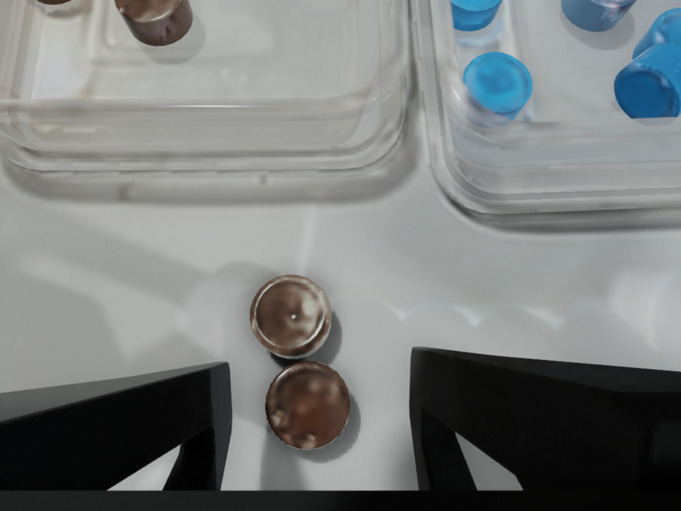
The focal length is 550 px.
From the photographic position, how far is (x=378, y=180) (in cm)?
15.4

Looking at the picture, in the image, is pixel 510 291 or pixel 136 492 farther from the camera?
pixel 510 291

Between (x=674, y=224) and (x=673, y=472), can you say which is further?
(x=674, y=224)

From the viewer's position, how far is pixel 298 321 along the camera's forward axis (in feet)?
0.436

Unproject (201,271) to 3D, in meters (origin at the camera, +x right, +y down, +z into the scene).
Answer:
(-0.037, 0.004, 0.147)

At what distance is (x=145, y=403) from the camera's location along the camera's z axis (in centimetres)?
6.6

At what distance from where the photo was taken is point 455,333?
5.63 inches

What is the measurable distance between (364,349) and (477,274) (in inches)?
1.43

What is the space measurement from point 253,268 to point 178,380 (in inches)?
2.83

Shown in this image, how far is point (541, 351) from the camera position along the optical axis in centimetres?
14.2

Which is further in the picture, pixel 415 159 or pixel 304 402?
pixel 415 159

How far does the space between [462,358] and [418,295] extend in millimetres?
77

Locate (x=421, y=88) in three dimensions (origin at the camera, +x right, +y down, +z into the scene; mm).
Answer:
(24, -49, 162)

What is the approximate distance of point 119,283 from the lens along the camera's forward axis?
0.479 ft

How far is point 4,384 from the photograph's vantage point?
0.139 m

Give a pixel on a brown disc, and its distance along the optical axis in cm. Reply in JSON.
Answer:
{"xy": [296, 416], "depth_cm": 12.5}

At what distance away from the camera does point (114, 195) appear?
0.501 ft
